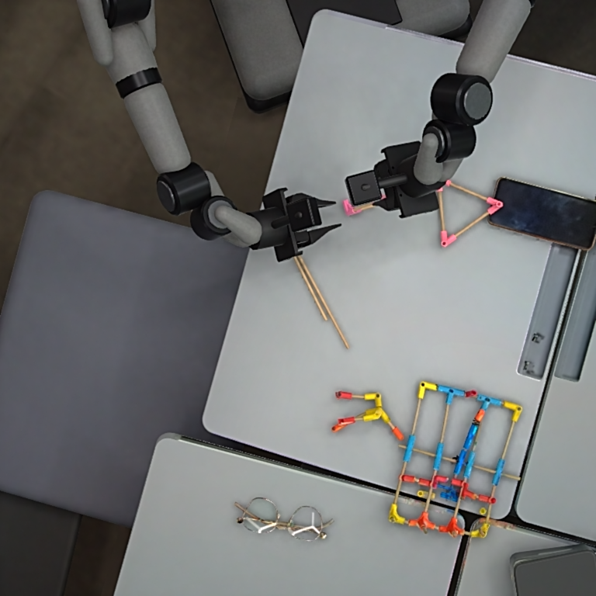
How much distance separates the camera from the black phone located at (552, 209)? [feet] 5.6 ft
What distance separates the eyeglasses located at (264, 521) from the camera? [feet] 5.7 ft
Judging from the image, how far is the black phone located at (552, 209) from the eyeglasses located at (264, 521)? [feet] 2.1 ft
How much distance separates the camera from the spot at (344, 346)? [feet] 5.7 ft
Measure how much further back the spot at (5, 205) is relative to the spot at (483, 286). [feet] 2.2 ft
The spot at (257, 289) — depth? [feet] 5.7 ft
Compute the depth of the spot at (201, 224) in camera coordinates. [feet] 5.2 ft
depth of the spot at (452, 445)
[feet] 5.7 ft
